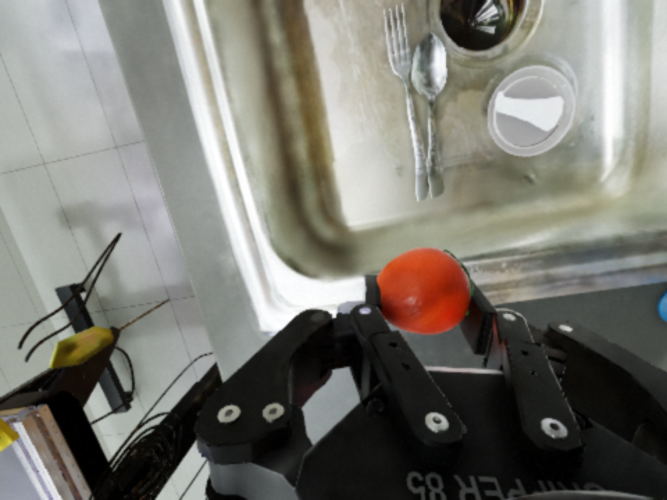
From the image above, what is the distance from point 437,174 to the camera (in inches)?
13.35

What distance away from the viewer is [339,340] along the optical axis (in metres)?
0.12

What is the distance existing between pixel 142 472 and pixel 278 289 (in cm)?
55.3

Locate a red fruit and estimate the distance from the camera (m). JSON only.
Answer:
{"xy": [421, 303], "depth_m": 0.130}

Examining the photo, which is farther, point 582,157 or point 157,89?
point 582,157

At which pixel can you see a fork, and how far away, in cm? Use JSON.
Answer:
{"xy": [398, 65], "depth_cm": 32.5}

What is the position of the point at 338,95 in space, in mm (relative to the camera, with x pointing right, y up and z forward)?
(8, 174, 344)

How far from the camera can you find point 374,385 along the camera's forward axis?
0.10m

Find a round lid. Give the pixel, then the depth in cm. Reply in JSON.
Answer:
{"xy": [523, 135], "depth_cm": 32.0}

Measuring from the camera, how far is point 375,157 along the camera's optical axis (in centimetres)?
35.3

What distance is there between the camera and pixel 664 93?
0.818 feet

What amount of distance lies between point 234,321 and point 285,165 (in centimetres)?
16.3

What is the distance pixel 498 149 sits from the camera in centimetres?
32.8

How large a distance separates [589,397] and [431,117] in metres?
0.30

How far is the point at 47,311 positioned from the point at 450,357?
173.5cm

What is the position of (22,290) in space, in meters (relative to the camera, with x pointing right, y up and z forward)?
(-1.283, -0.171, 1.392)

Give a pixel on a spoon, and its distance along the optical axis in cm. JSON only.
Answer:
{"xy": [431, 79], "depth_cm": 32.5}

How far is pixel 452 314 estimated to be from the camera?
0.13 meters

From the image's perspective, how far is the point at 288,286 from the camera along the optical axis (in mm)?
267

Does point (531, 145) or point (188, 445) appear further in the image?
point (188, 445)
